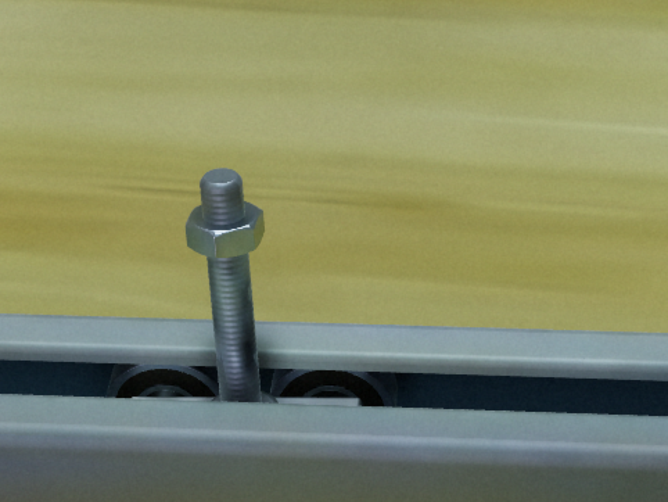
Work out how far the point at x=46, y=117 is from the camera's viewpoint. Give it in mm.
841 mm
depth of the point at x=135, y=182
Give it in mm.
804 mm
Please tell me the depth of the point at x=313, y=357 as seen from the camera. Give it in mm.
657 mm
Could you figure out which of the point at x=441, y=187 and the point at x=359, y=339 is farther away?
the point at x=441, y=187
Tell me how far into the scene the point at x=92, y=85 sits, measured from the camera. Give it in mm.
855 mm
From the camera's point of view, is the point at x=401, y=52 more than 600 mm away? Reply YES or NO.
YES
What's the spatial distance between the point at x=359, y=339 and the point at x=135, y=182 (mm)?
168 mm
